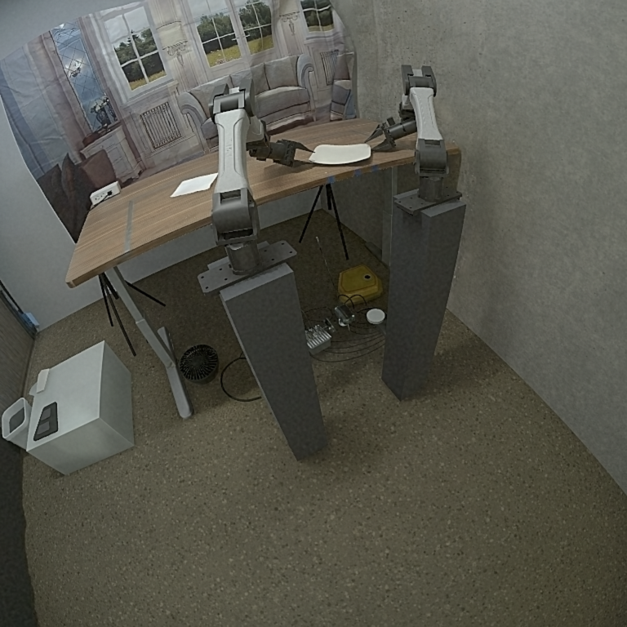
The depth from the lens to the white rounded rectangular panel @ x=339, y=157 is 40.8 in.
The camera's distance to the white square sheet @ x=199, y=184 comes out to 40.7 in.
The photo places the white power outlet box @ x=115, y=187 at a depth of 45.3 in.
